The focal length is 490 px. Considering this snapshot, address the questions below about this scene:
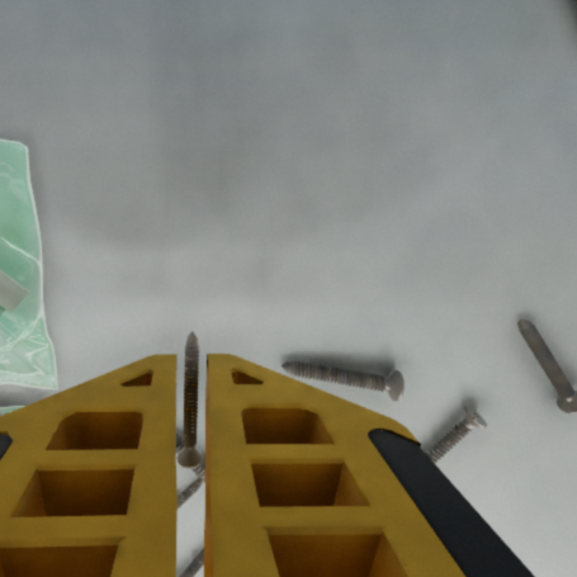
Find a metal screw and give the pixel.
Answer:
(185, 458)

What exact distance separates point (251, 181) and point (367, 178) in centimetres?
2.5

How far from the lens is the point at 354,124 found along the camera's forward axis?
0.099m

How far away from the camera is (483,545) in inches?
1.97

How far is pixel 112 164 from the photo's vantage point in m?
0.091

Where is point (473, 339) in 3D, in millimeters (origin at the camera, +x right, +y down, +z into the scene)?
(44, 11, 131)

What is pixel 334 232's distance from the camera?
10.9cm

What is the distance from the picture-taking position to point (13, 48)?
0.253 ft

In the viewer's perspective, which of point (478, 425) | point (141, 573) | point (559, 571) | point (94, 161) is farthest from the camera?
point (559, 571)

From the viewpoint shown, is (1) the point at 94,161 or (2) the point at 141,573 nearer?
(2) the point at 141,573

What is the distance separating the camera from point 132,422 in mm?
68

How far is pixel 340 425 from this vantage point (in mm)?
68

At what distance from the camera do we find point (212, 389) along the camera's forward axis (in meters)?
0.074

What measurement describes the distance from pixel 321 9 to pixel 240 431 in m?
0.075

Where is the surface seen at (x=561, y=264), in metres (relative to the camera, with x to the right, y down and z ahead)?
(0.062, -0.007, 0.127)

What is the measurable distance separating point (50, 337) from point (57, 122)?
4.8 cm

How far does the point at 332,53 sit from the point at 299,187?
0.027m

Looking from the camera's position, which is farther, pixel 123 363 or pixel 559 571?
pixel 559 571
